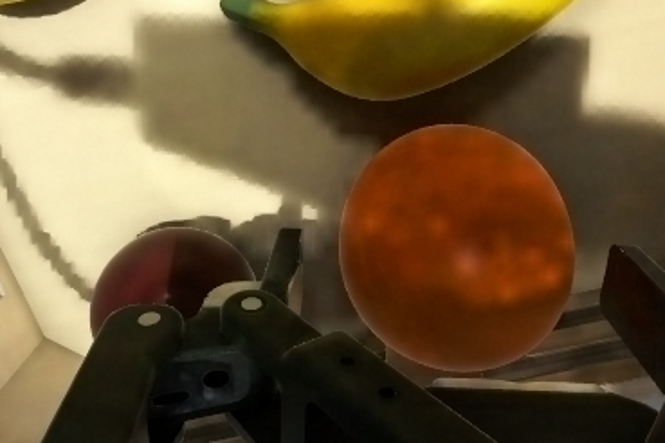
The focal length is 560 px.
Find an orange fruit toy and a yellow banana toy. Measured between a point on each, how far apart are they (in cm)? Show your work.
Orange fruit toy: pixel (409, 236), depth ~ 14.0 cm
Yellow banana toy: pixel (476, 18), depth ~ 14.8 cm
Gap in the image plane ~ 5.9 cm
Depth gap = 14.8 - 14.0 = 0.8 cm
Distance = sqrt(gap in the image plane**2 + depth gap**2) = sqrt(5.9**2 + 0.8**2) = 6.0 cm
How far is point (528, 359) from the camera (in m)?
0.19
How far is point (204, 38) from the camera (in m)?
0.18
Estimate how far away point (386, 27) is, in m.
0.15
